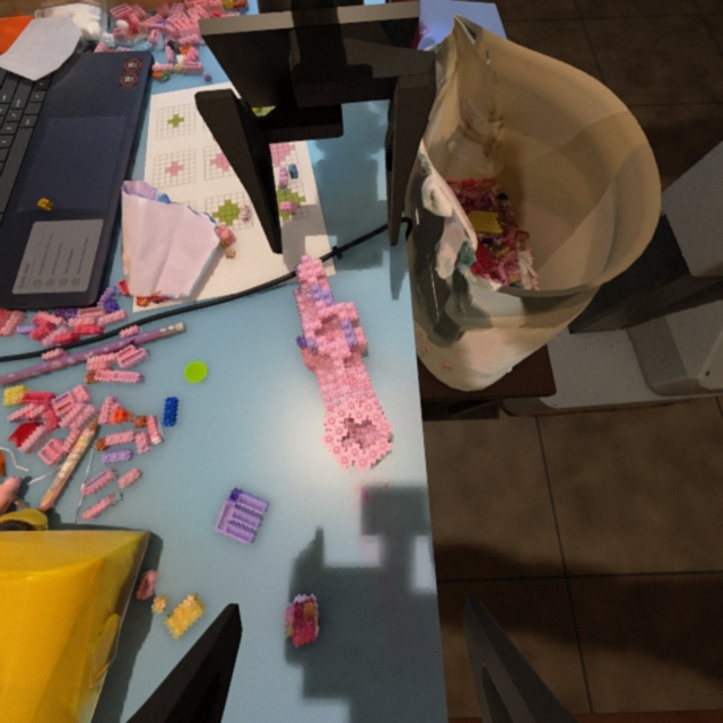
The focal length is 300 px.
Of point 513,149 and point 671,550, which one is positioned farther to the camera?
point 671,550

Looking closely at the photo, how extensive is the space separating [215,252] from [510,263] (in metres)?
0.419

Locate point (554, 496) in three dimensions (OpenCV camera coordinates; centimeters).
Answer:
(58.5, 41.0, 90.7)

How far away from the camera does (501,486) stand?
3.005 feet

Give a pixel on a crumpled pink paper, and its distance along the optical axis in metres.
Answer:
(167,231), 0.278 metres

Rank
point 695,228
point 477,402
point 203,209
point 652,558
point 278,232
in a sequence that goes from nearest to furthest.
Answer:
point 278,232 → point 203,209 → point 695,228 → point 477,402 → point 652,558

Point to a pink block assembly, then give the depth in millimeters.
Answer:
[332,438], 171 millimeters

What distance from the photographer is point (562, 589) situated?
84.2 centimetres

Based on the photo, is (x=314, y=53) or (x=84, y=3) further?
(x=84, y=3)

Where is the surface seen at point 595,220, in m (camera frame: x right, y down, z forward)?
(0.280, -0.168, 0.357)

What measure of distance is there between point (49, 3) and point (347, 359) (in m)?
0.591

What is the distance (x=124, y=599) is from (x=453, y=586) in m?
0.913

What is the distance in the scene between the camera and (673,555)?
862mm

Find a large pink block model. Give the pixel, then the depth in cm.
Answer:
[331,337], 22.6 cm

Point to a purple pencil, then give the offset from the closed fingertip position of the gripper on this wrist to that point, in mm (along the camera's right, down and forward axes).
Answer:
[115, 347], offset (-209, -95, 160)

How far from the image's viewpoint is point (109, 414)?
0.241 m

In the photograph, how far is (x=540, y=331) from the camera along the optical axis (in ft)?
0.985

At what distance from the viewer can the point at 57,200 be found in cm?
29.8

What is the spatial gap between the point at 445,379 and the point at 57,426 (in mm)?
448

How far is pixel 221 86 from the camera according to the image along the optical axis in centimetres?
35.0

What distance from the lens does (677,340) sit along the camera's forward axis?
2.180ft
